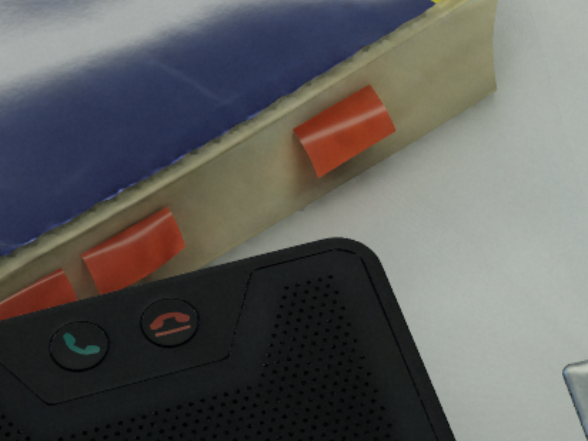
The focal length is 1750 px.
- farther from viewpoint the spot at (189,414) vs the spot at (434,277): The spot at (434,277).
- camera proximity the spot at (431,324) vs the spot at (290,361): The spot at (290,361).
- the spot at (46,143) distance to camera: 44 centimetres.
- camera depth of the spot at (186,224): 45 centimetres.
